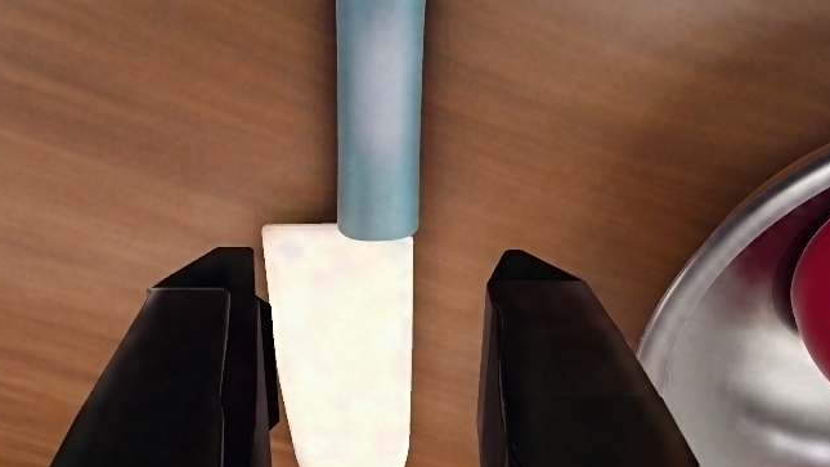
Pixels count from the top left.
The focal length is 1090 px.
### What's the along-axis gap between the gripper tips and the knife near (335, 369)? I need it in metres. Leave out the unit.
0.058

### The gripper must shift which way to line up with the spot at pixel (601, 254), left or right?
right

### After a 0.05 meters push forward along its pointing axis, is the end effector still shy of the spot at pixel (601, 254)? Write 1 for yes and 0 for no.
1

